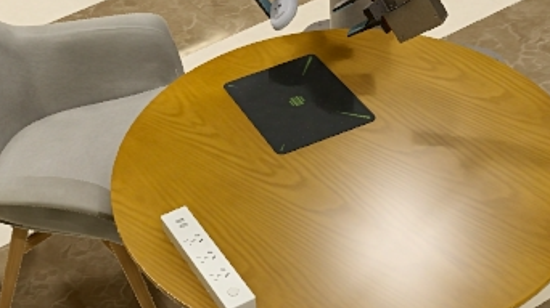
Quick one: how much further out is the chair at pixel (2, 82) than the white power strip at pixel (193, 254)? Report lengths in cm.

81 centimetres

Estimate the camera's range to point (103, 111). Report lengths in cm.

239 centimetres

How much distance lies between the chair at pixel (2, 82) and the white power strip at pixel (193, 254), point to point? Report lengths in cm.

103 centimetres

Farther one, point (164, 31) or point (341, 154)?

Point (164, 31)

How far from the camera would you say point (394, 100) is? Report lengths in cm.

188 centimetres

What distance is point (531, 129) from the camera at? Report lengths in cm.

179 centimetres

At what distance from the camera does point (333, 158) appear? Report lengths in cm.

177 centimetres

